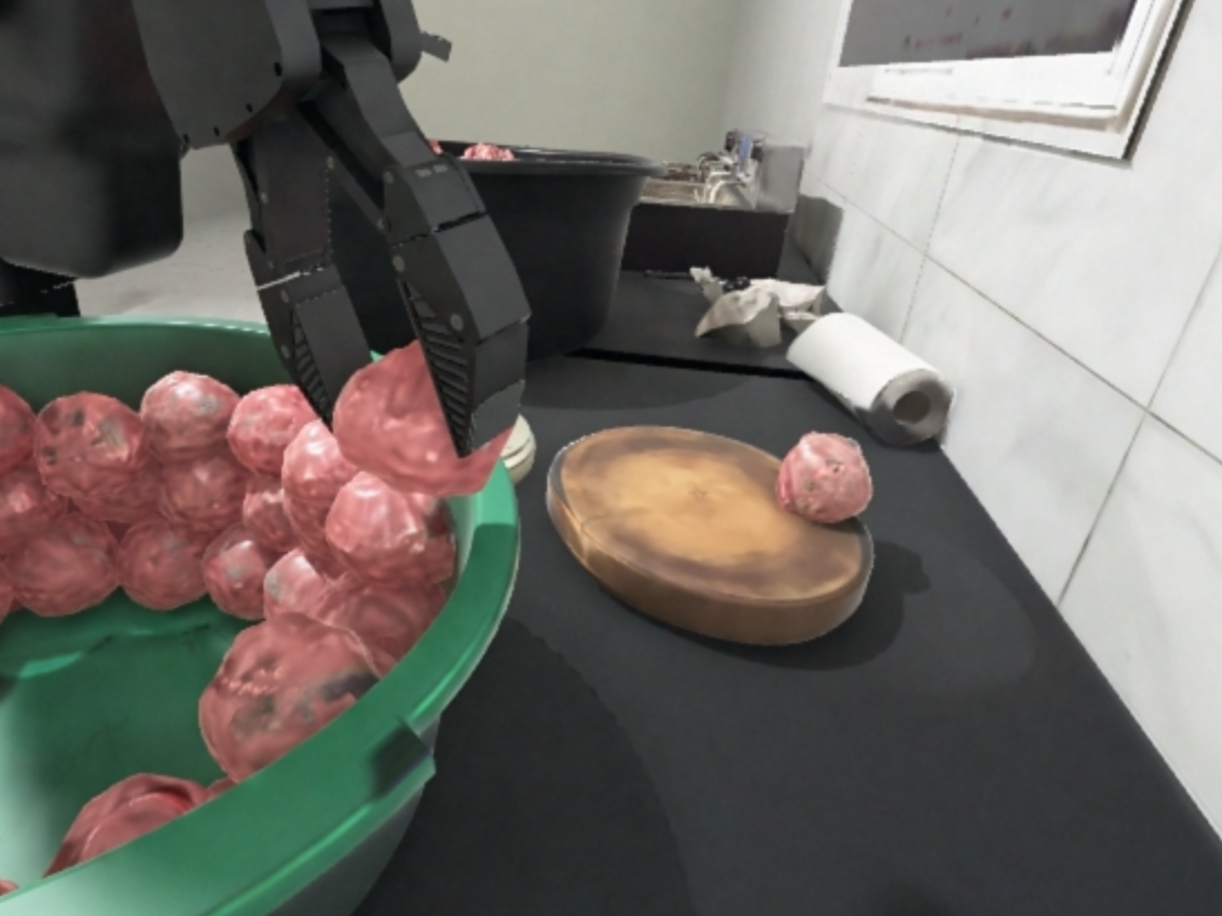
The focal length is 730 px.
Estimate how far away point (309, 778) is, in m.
0.200
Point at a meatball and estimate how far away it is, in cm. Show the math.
Position in the image: (374, 441)
Edge pixels: (353, 376), (482, 487)
Size in pixels = √((482 - 353)² + (487 - 376)²) = 170 px
Actual size ≈ 6.3 cm
Depth = focal length · actual size / size in pixels = 730 · 6.3 / 170 = 27.1 cm
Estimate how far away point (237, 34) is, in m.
0.213
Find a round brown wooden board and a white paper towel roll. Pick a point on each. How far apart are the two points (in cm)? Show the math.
Round brown wooden board: at (698, 557), depth ≈ 50.2 cm
White paper towel roll: at (870, 378), depth ≈ 76.2 cm
Offset across the image ≈ 28.2 cm
Depth offset = 76.2 - 50.2 = 26.0 cm
Straight-line distance = √(offset across the image² + depth offset²) = √(28.2² + 26.0²) = 38.4 cm
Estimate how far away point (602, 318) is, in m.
0.984
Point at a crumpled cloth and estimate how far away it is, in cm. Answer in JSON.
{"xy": [796, 302], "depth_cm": 110.1}
